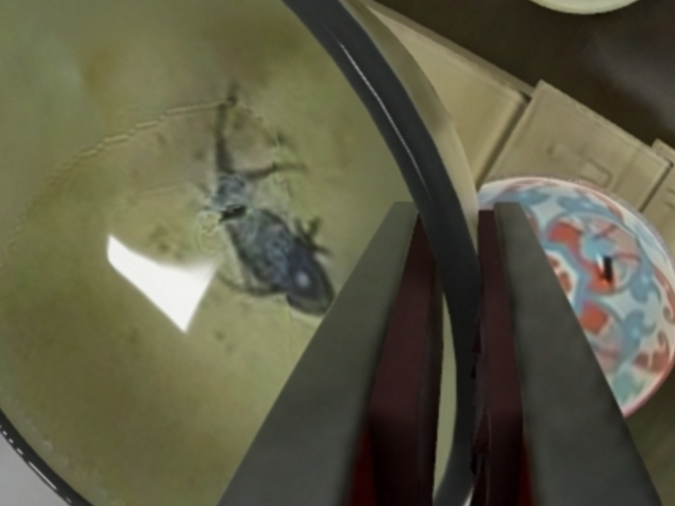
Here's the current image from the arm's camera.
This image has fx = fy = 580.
Q: I want to know how far the surface at (270, 64) is from the camera. [m] A rough figure will do. Number only.
A: 0.10
Q: Which one is closer up, the surface at (366, 486) or the surface at (149, 497)?
A: surface at (366, 486)
Q: Which is at less depth: the surface at (552, 116) or the surface at (65, 329)?
A: surface at (65, 329)
Q: How far back from the lens is the surface at (35, 146) (m)? A rough figure will do. Number only.
A: 0.11
Q: What's the camera depth reading for the surface at (86, 233) (m)? A rough figure will do. Number only.
A: 0.13
